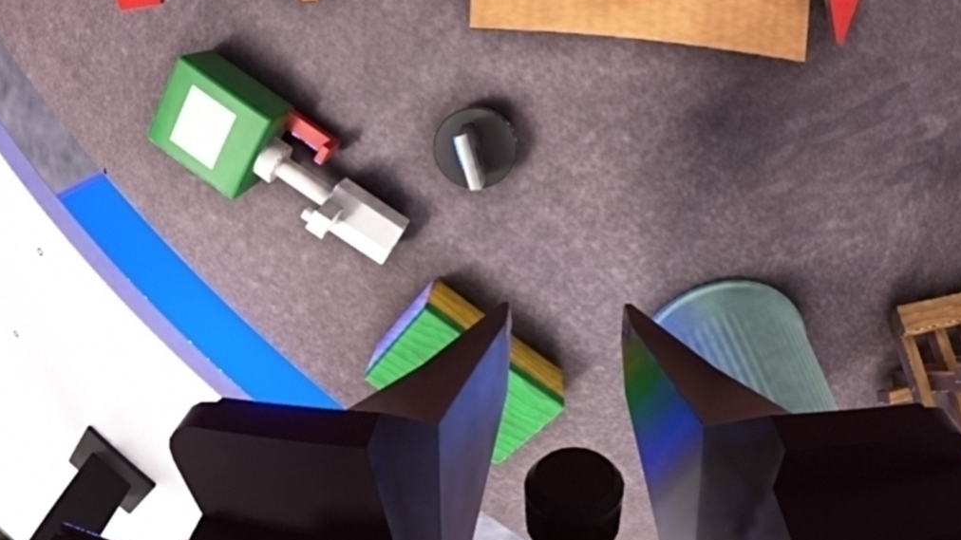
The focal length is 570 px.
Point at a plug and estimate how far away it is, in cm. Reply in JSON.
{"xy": [461, 149], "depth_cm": 18.1}
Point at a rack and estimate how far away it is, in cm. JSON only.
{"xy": [958, 310], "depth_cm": 23.4}
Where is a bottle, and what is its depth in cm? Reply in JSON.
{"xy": [235, 123], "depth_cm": 17.9}
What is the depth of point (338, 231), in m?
0.203
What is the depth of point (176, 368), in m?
0.252
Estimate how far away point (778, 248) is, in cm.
23.4
